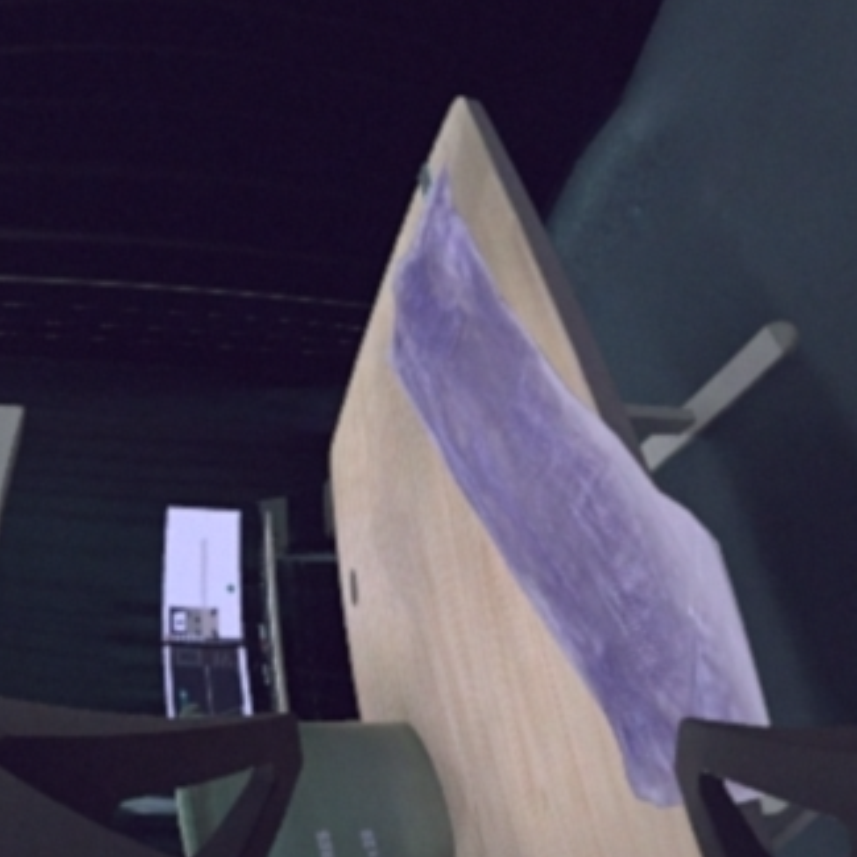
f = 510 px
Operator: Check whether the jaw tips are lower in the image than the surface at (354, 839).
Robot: Nope.
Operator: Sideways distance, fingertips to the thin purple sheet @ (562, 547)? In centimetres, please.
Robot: Roughly 2.6cm right.
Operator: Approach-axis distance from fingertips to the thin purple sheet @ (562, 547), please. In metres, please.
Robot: 0.094m ahead.
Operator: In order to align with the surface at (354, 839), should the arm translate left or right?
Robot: Looks like left.
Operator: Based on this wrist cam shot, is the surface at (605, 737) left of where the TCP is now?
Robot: Nope.
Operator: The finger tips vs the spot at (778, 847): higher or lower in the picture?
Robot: The finger tips are higher in the picture.
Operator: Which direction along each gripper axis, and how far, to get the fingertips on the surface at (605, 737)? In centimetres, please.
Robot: It's 4.4cm right, 5.0cm down and 8.8cm forward.
